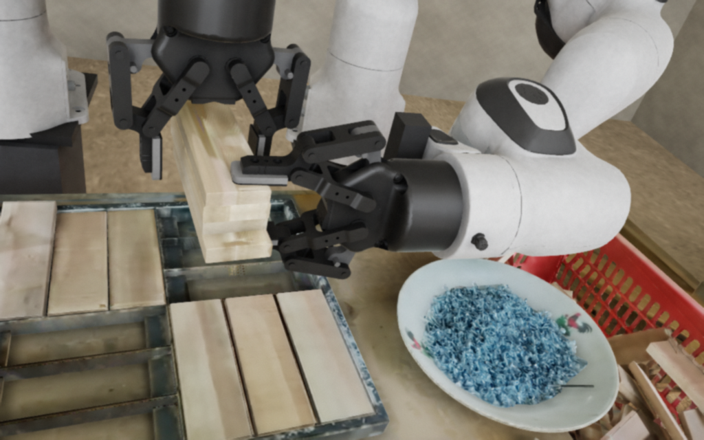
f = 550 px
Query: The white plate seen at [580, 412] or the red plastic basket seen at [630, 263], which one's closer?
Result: the white plate
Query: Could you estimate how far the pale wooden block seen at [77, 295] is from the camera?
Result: 48.2 centimeters
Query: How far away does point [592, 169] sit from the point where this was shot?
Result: 47.2 centimeters
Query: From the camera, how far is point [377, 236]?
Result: 44.0 centimeters
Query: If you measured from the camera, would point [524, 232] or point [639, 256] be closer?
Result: point [524, 232]
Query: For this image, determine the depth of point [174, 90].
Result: 37.2 centimeters
